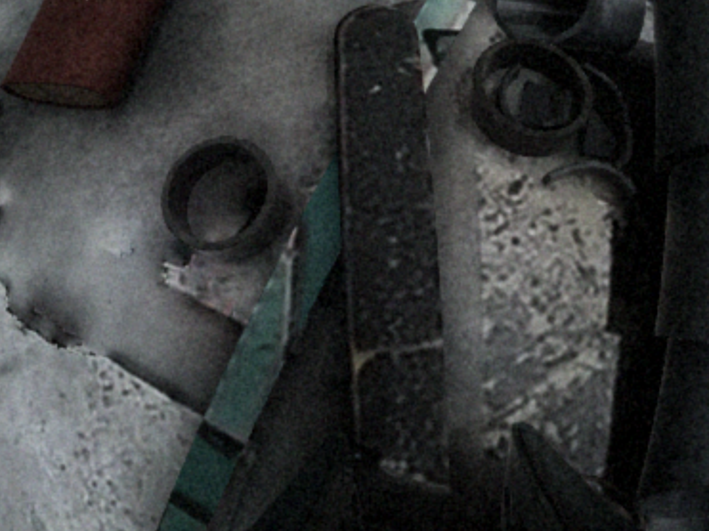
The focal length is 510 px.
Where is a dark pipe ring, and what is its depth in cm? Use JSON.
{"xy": [188, 163], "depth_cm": 10.6}
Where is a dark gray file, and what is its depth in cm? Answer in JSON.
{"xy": [381, 218], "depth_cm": 10.4}
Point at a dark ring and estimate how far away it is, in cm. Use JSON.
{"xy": [503, 52], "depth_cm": 10.3}
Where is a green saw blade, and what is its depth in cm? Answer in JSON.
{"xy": [203, 484], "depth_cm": 10.9}
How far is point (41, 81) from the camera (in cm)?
9.9
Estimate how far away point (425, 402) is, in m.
0.103
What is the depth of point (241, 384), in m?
0.109
